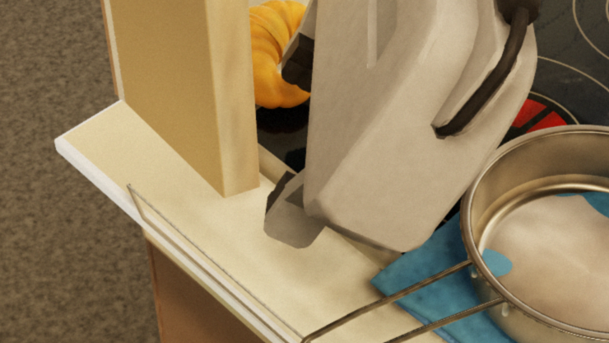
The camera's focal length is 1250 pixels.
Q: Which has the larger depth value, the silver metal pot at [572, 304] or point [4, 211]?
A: point [4, 211]
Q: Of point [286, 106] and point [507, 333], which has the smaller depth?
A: point [507, 333]
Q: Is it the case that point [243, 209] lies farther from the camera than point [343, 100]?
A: yes
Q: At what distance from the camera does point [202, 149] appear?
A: 483 millimeters
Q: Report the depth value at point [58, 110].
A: 1501 millimeters
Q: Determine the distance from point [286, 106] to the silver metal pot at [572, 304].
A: 145 millimeters
